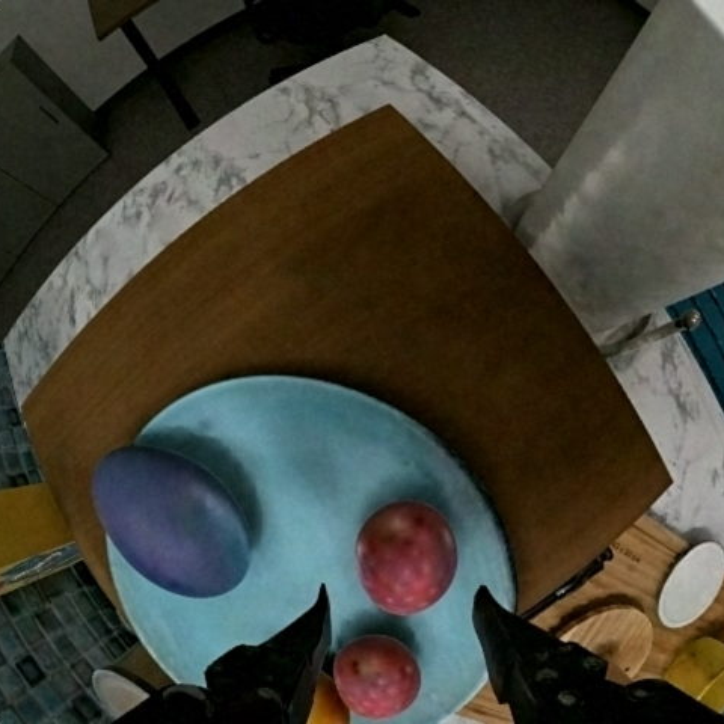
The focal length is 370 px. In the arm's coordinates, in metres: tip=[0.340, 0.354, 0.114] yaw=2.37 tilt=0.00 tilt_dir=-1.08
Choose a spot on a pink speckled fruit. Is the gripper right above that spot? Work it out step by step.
Pink speckled fruit: at (403, 531)
Where the gripper would land: (404, 586)
Gap right in the image: about 0.000 m
Gap up in the image: about 0.026 m
Image right, in the arm's axes = (cos(yaw), sin(yaw)) = (cos(2.37), sin(2.37)) = (-0.717, 0.697)
Image up, in the arm's axes = (-sin(yaw), cos(yaw)) = (-0.697, -0.717)
Move = gap right * image right + gap up * image up = 0.000 * (-0.717, 0.697) + 0.026 * (-0.697, -0.717) = (-0.018, -0.019) m
New position = tip + move = (0.340, 0.354) + (-0.018, -0.019) = (0.322, 0.335) m
Distance to move = sqrt((-0.018)^2 + (-0.019)^2) = 0.026 m
Lined up (within 0.02 m)? 0.026 >= 0.02, so no
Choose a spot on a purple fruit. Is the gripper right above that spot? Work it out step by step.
Purple fruit: at (196, 518)
Where the gripper would land: (404, 586)
Gap right in the image: about -0.097 m
Gap up in the image: about 0.028 m
Image right, in the arm's axes = (cos(yaw), sin(yaw)) = (cos(2.37), sin(2.37)) = (-0.717, 0.697)
Image up, in the arm's axes = (-sin(yaw), cos(yaw)) = (-0.697, -0.717)
Move = gap right * image right + gap up * image up = -0.097 * (-0.717, 0.697) + 0.028 * (-0.697, -0.717) = (0.050, -0.088) m
New position = tip + move = (0.340, 0.354) + (0.050, -0.088) = (0.390, 0.266) m
Distance to move = sqrt(0.050^2 + (-0.088)^2) = 0.101 m
Lined up (within 0.02 m)? 0.101 >= 0.02, so no
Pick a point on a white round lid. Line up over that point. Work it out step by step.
White round lid: at (705, 564)
Where the gripper would land: (404, 586)
Gap right in the image: about 0.348 m
Gap up in the image: about -0.119 m, after correcting for the viewing angle (in raw pixels, the point is above the landing spot)
Image right, in the arm's axes = (cos(yaw), sin(yaw)) = (cos(2.37), sin(2.37)) = (-0.717, 0.697)
Image up, in the arm's axes = (-sin(yaw), cos(yaw)) = (-0.697, -0.717)
Move = gap right * image right + gap up * image up = 0.348 * (-0.717, 0.697) + (-0.119) * (-0.697, -0.717) = (-0.167, 0.328) m
New position = tip + move = (0.340, 0.354) + (-0.167, 0.328) = (0.173, 0.682) m
Distance to move = sqrt((-0.167)^2 + 0.328^2) = 0.368 m
Lined up before moving (within 0.02 m)? 0.368 >= 0.02, so no
